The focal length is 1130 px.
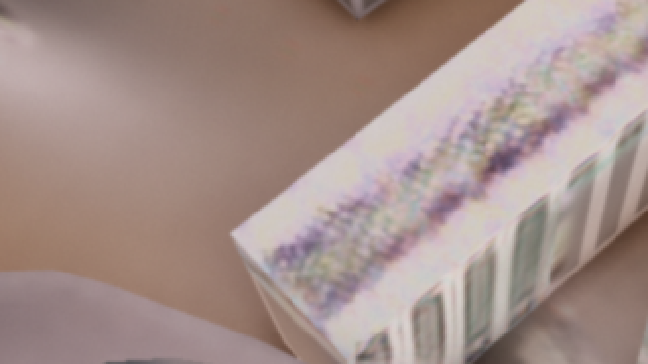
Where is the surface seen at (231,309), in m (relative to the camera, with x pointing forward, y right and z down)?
(0.385, -0.032, 0.044)

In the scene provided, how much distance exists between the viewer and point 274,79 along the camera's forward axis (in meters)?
0.427

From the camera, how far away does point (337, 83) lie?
0.424 meters

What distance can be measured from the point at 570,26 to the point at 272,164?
0.132 meters

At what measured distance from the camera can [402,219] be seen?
297mm

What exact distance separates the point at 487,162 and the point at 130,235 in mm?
153

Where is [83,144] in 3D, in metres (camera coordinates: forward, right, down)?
(0.422, -0.089, -0.014)

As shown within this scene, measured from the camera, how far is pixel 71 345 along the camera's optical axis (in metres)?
0.227

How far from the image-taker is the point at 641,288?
375 millimetres

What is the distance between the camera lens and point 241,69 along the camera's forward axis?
431 mm

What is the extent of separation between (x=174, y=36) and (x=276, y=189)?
0.080 m

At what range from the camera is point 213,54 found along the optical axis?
43.5 cm

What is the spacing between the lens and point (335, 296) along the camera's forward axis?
0.288 m

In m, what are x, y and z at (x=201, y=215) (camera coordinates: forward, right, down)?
(0.404, -0.044, 0.012)

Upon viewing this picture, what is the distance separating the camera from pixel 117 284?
1.293 ft
